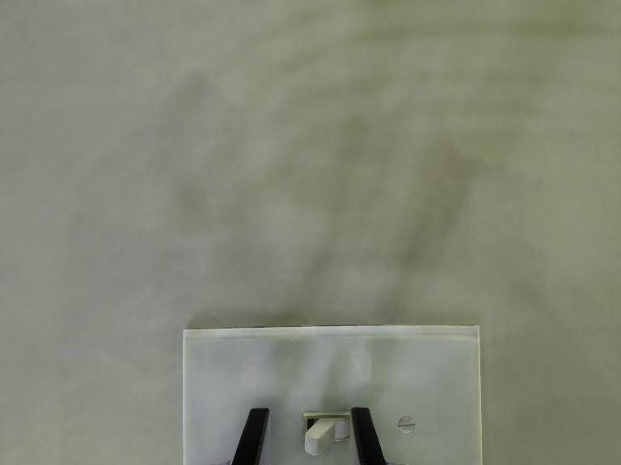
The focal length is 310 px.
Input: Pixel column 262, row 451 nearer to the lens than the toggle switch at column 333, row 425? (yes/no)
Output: Yes
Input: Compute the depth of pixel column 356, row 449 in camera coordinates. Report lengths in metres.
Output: About 0.097 metres
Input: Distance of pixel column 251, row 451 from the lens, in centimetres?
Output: About 9.4 centimetres
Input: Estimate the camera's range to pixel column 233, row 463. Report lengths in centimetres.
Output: About 8.9 centimetres
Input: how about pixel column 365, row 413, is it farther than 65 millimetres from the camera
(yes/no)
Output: Yes
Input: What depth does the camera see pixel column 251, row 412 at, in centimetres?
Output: About 11.7 centimetres
